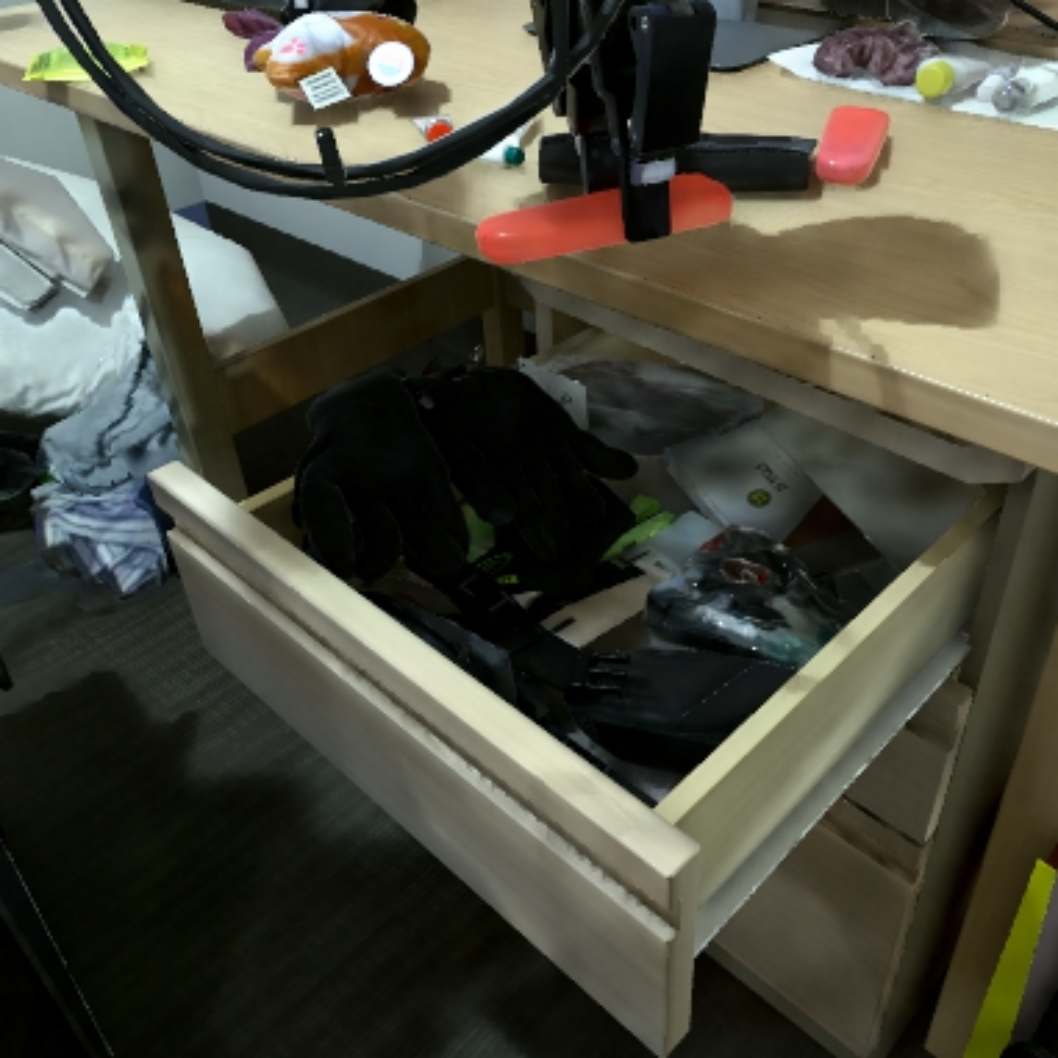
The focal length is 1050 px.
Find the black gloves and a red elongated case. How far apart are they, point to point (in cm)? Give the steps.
Black gloves: pixel (520, 445), depth ≈ 64.3 cm
Red elongated case: pixel (534, 231), depth ≈ 46.2 cm
Gap in the image plane ≈ 9.0 cm
Depth gap = 64.3 − 46.2 = 18.1 cm
Total distance = √(gap in the image plane² + depth gap²) = √(9.0² + 18.1²) = 20.2 cm
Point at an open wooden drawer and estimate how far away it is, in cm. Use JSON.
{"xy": [323, 665], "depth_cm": 52.6}
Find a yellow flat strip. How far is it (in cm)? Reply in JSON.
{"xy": [1017, 995], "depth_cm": 80.8}
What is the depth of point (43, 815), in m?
1.197
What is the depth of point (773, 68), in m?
0.893
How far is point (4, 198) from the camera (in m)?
1.550
